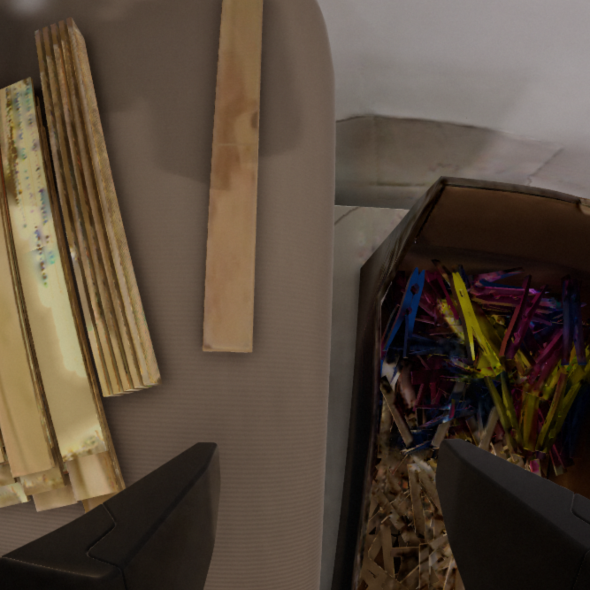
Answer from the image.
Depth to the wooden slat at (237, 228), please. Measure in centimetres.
21.1 cm.

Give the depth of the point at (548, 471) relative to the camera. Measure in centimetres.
56.5 cm.

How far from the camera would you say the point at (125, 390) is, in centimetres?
18.4 cm.

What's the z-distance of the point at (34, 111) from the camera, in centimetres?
21.2 cm.

